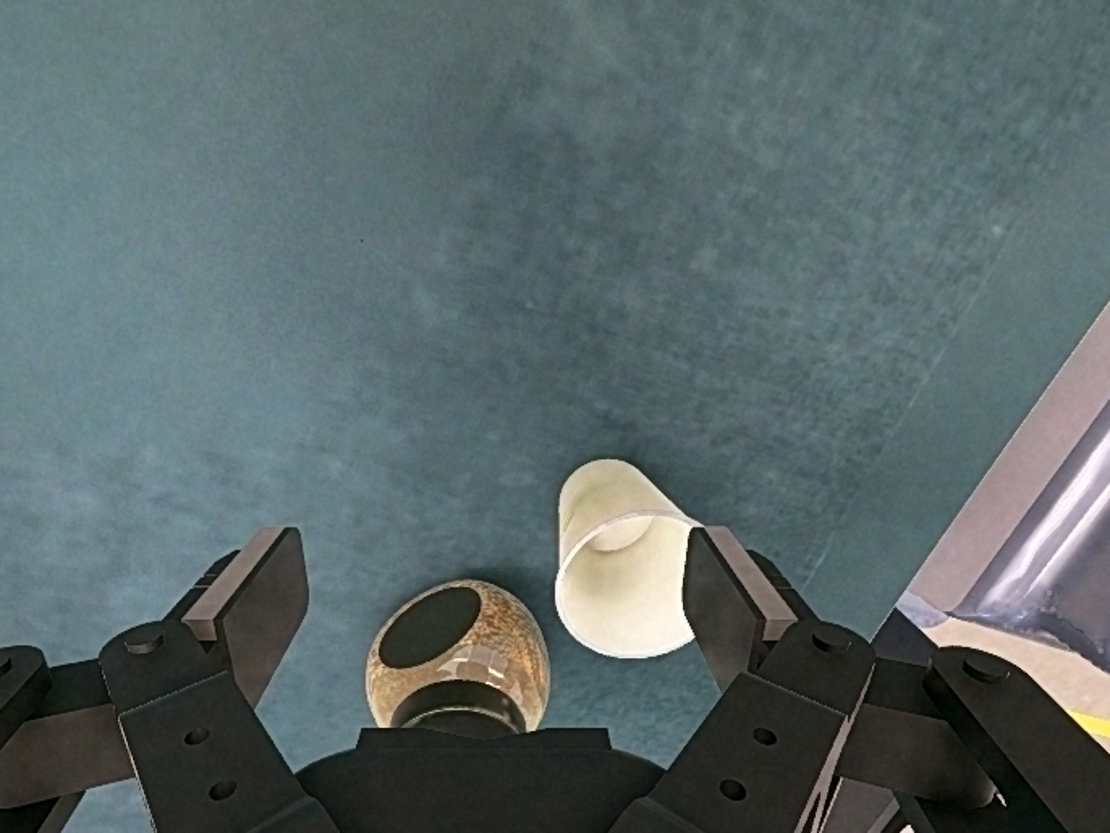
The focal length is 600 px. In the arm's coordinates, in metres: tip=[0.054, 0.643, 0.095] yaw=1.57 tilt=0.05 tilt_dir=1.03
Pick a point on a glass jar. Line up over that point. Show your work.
Glass jar: at (453, 615)
Spot straight below the gripper: (486, 377)
Offset right in the image ≈ -0.019 m
Offset up in the image ≈ -0.111 m
Image right, in the arm's axes = (cos(yaw), sin(yaw)) = (cos(1.57), sin(1.57)) = (0.001, 1.000)
Image up, in the arm's axes = (-sin(yaw), cos(yaw)) = (-1.000, 0.001)
Move = offset right * image right + offset up * image up = -0.019 * (0.001, 1.000) + (-0.111) * (-1.000, 0.001) = (0.111, -0.019) m
New position = tip + move = (0.054, 0.643) + (0.111, -0.019) = (0.165, 0.624) m
Length of the move = sqrt(0.111^2 + (-0.019)^2) = 0.113 m
Lined up already (within 0.02 m)? 0.113 >= 0.02, so no
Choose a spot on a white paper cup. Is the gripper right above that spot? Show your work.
White paper cup: at (633, 524)
Spot straight below the gripper: (486, 377)
Offset right in the image ≈ 0.079 m
Offset up in the image ≈ -0.082 m
Image right, in the arm's axes = (cos(yaw), sin(yaw)) = (cos(1.57), sin(1.57)) = (0.001, 1.000)
Image up, in the arm's axes = (-sin(yaw), cos(yaw)) = (-1.000, 0.001)
Move = offset right * image right + offset up * image up = 0.079 * (0.001, 1.000) + (-0.082) * (-1.000, 0.001) = (0.082, 0.079) m
New position = tip + move = (0.054, 0.643) + (0.082, 0.079) = (0.136, 0.722) m
Length of the move = sqrt(0.082^2 + 0.079^2) = 0.114 m
Lined up (within 0.02 m)? 0.114 >= 0.02, so no
